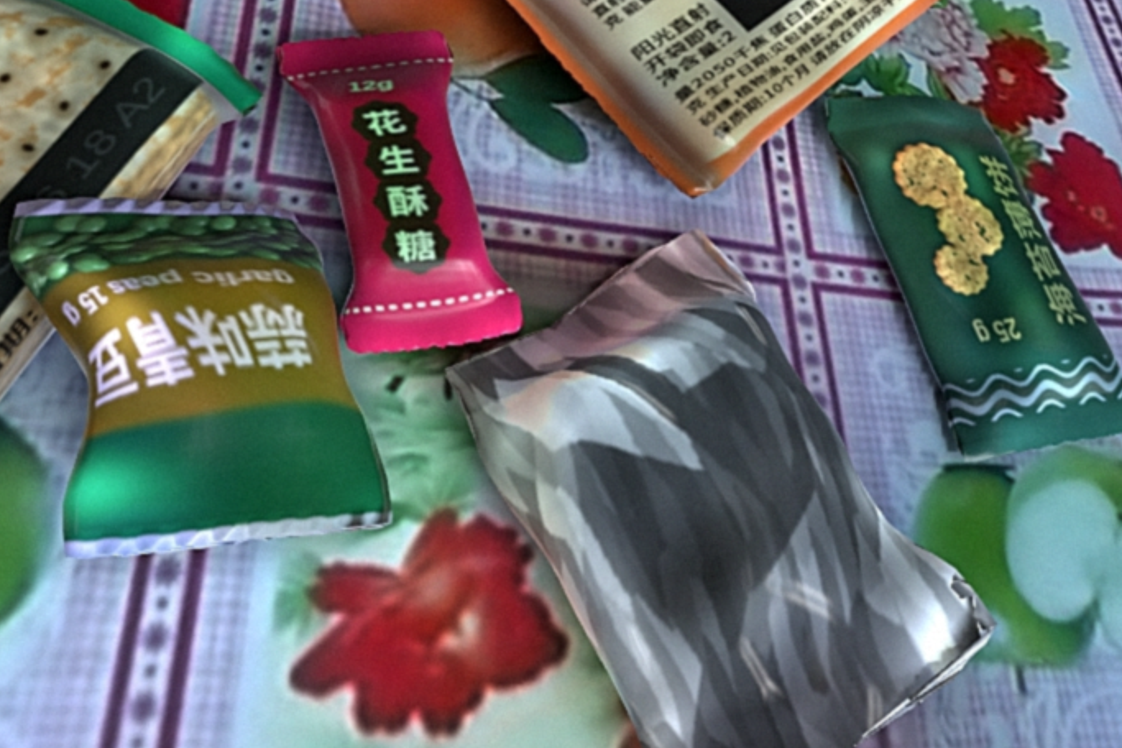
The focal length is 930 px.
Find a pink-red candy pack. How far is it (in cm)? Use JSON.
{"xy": [436, 247], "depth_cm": 16.7}
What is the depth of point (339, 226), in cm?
18.4
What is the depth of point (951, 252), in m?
0.221
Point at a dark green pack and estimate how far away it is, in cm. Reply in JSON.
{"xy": [1009, 300], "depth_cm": 21.9}
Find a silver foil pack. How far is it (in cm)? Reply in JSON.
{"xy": [705, 513], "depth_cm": 15.2}
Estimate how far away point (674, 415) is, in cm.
16.1
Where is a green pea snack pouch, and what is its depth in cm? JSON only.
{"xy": [219, 390], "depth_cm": 13.9}
